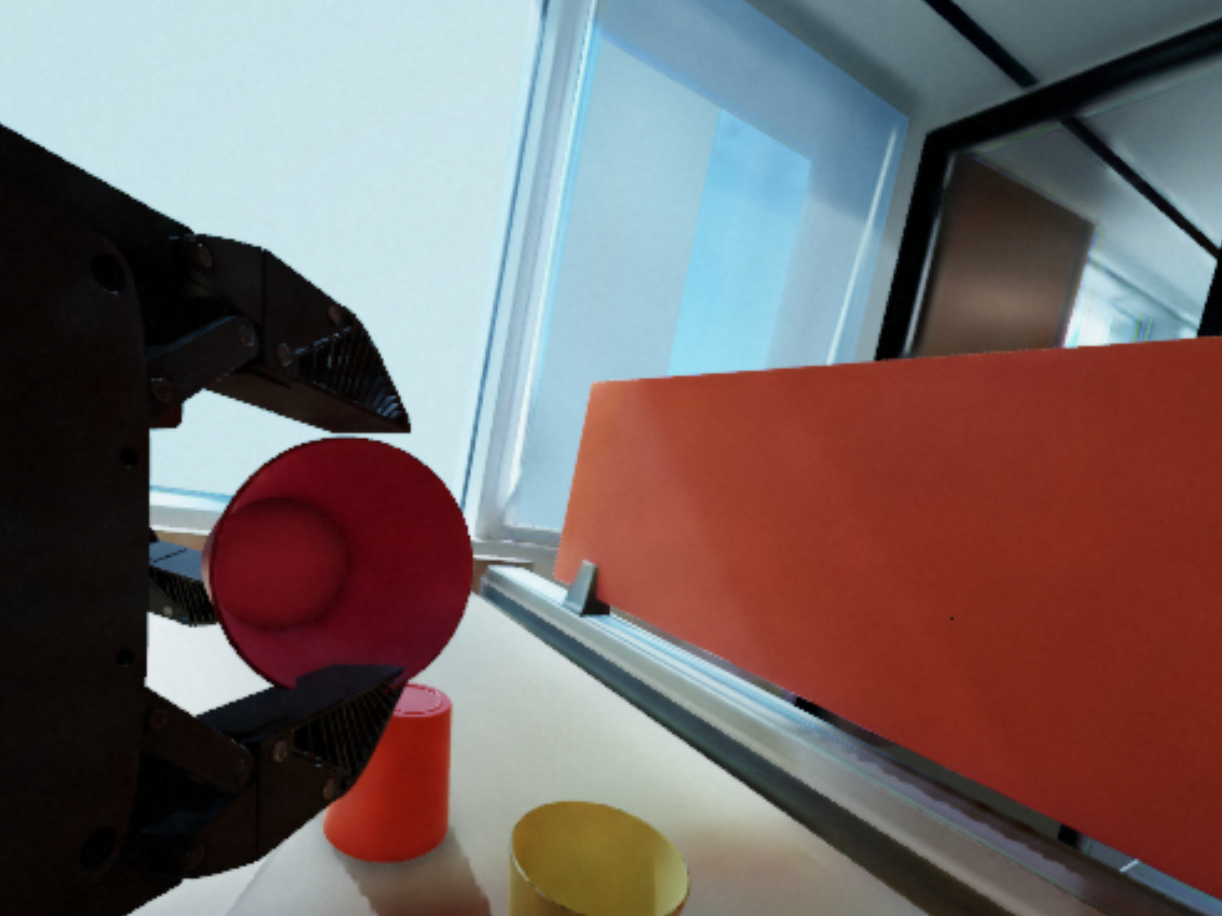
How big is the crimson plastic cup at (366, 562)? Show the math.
Actual size ≈ 7.7 cm
Endpoints: (201, 562), (472, 562)
Apparent size = 472 − 201 = 271 px
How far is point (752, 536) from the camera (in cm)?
58.9
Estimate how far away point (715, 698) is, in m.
0.574
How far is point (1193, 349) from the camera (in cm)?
33.8
